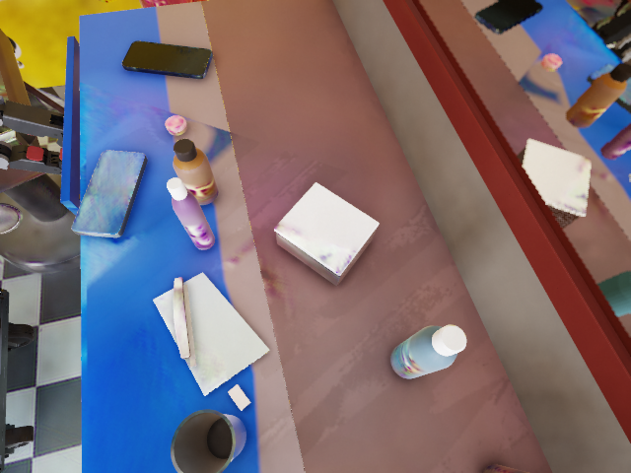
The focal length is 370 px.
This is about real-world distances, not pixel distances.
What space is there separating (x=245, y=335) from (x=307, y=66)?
1.807 ft

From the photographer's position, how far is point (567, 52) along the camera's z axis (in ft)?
1.036

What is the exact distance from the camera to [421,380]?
49.3 centimetres

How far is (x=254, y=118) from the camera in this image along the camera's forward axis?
0.683m

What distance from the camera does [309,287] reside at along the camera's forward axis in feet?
1.785

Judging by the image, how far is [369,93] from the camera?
2.380 feet

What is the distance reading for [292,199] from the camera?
2.000ft

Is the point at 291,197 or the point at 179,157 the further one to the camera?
the point at 291,197

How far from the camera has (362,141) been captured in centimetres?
67.1

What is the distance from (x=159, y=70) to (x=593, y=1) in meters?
0.688

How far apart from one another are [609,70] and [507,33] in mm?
124

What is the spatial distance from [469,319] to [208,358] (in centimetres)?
37.3

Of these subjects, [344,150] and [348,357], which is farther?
[344,150]

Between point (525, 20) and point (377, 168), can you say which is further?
point (377, 168)

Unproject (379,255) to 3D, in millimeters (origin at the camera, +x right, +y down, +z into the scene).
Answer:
(99, 30, 572)

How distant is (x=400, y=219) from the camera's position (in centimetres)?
60.2

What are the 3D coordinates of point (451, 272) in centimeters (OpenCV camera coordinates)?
(20.9, 5.6, 56.4)
